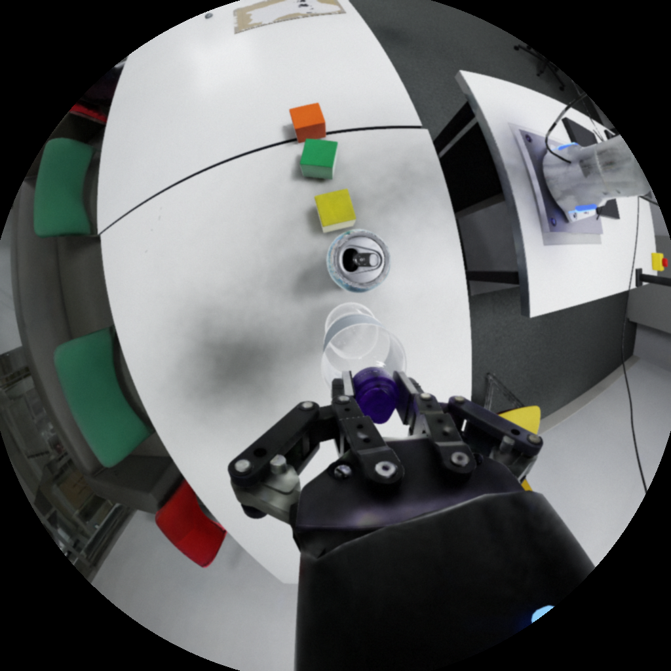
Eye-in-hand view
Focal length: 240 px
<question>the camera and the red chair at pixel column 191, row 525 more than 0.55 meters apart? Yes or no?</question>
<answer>Yes.</answer>
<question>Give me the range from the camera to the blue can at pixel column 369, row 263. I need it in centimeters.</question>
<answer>21.7 centimeters from the camera.</answer>
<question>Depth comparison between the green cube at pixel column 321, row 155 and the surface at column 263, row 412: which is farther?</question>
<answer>The surface at column 263, row 412 is farther.</answer>
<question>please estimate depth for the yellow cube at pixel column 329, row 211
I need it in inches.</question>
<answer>About 12.1 inches from the camera.</answer>
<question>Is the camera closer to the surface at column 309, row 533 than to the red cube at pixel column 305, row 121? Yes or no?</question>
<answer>Yes.</answer>
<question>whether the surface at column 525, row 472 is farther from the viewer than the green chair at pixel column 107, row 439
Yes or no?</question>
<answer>No.</answer>
